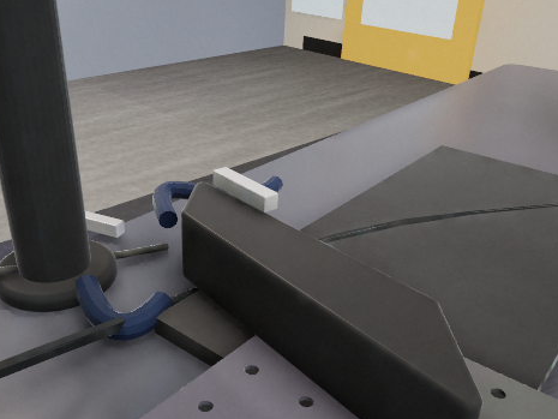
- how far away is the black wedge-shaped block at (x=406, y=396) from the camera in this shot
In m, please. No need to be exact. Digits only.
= 0.18
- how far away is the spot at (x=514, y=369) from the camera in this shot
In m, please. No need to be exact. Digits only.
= 0.24
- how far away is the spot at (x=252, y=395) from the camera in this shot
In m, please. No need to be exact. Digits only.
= 0.21
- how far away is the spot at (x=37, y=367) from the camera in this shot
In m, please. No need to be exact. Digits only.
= 0.23
